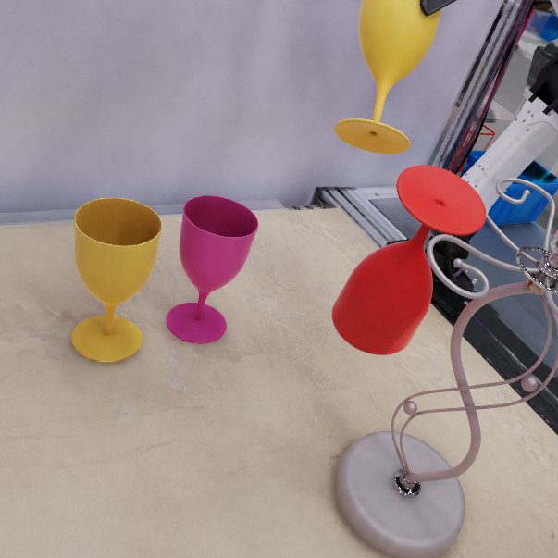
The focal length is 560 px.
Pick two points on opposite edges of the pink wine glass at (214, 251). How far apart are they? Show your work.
True size ≈ 18.4 cm
Opposite edges: (200, 344), (223, 197)
Size in pixels = √((223 − 200)² + (344 − 197)²) = 149 px
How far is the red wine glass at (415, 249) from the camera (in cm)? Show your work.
True size ≈ 18.1 cm
Opposite edges: (364, 351), (454, 174)
Size in pixels = √((454 − 364)² + (351 − 174)²) = 199 px
Depth = focal length × true size / size in pixels = 560 × 18.1 / 199 = 50.9 cm
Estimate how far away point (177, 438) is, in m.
0.59
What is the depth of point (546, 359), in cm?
92.6
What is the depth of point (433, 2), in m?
0.53
